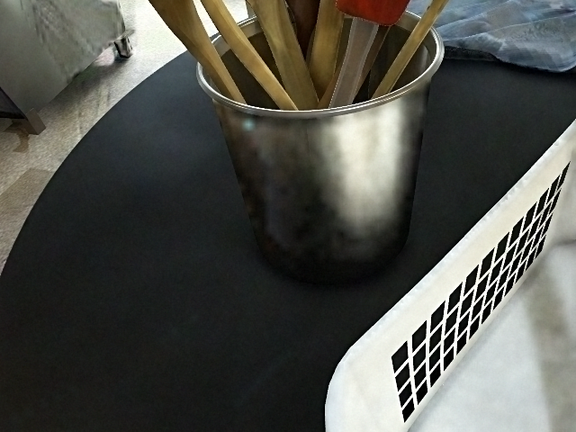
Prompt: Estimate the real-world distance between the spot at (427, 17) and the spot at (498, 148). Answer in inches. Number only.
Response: 8.7

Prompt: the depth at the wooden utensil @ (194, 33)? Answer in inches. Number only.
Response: 8.6

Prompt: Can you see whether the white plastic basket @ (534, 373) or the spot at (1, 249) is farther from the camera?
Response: spot at (1, 249)

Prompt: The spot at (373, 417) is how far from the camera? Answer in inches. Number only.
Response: 8.1

